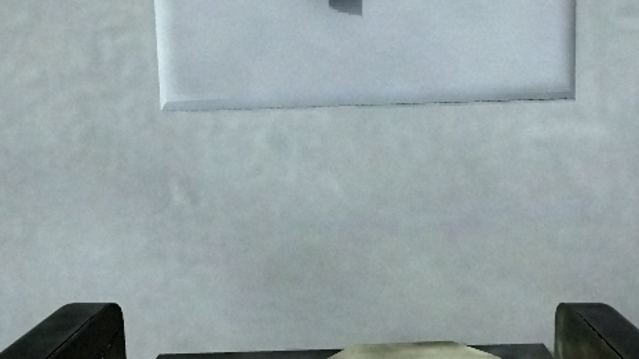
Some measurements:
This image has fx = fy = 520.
would 10 centimetres of forward travel leave the gripper short of the point at (x=277, y=74)

nope

Tell me whether the point at (x=277, y=74) is above or below the gripper axis in the wrist view, and how far. Measure in centimeters.

up: 4.2 centimetres

Which direction and how far sideways to align the fingertips with the point at (x=277, y=74) (centimeters)?

left: 1.8 centimetres

